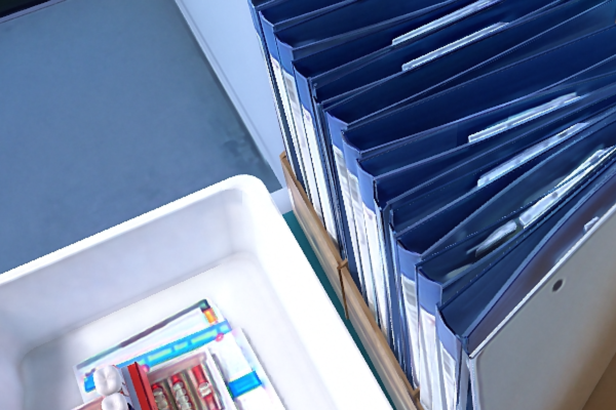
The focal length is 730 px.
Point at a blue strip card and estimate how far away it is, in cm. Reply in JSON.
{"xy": [204, 322], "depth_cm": 72.9}
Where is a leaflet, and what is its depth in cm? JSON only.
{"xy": [256, 409], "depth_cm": 67.7}
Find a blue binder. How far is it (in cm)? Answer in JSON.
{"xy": [453, 189], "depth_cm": 44.3}
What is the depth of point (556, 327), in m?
0.454
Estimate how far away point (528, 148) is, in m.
0.450
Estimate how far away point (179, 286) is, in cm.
75.4
